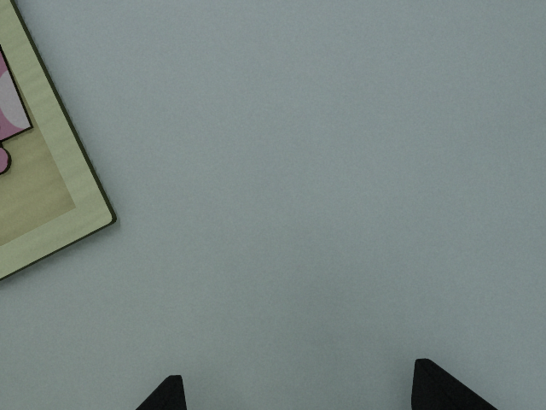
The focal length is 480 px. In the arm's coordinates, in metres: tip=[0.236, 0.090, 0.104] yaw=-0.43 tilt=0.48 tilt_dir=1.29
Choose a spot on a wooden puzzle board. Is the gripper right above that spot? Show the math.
Wooden puzzle board: at (59, 195)
Spot straight below the gripper: (301, 352)
Gap right in the image: about -0.073 m
Gap up in the image: about 0.050 m
Image right, in the arm's axes = (cos(yaw), sin(yaw)) = (cos(-0.43), sin(-0.43)) = (0.909, -0.417)
Image up, in the arm's axes = (-sin(yaw), cos(yaw)) = (0.417, 0.909)
Move = gap right * image right + gap up * image up = -0.073 * (0.909, -0.417) + 0.050 * (0.417, 0.909) = (-0.046, 0.076) m
Target = tip + move = (0.236, 0.090) + (-0.046, 0.076) = (0.190, 0.166) m
Length of the move = sqrt((-0.046)^2 + 0.076^2) = 0.089 m
Lined up (within 0.02 m)? 0.089 >= 0.02, so no
